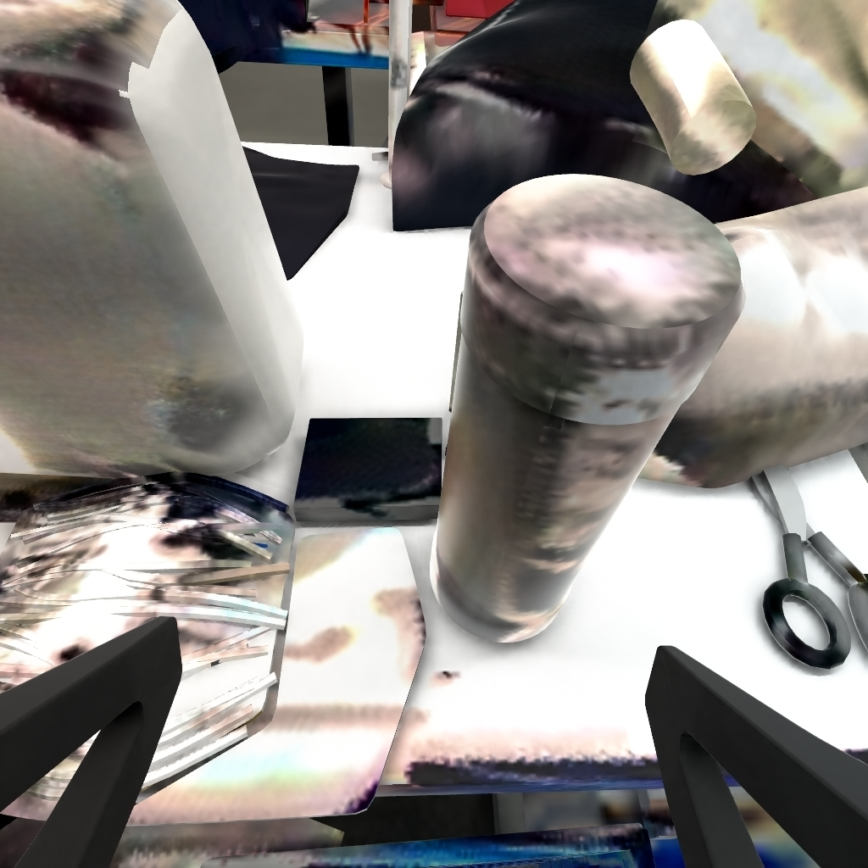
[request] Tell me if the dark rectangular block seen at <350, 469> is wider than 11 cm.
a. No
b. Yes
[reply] a
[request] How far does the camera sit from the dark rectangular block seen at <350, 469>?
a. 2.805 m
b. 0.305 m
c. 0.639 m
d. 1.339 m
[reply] b
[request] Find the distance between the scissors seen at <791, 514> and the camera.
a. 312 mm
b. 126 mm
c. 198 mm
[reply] a
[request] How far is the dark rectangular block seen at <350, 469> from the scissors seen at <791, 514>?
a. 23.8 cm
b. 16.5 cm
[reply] a
